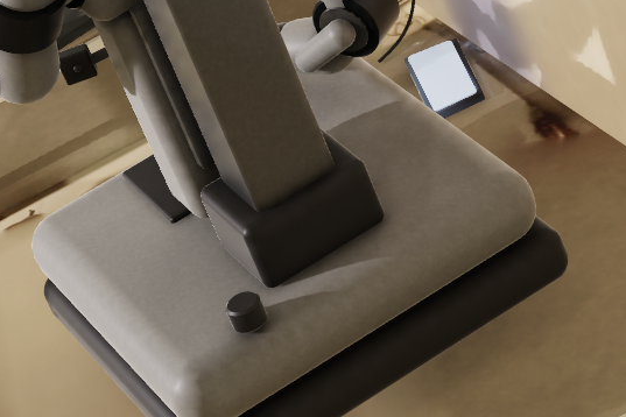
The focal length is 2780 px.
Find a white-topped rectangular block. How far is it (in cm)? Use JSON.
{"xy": [443, 68], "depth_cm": 369.0}
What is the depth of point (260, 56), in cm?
296.4
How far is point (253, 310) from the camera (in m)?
2.995
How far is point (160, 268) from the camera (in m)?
3.163
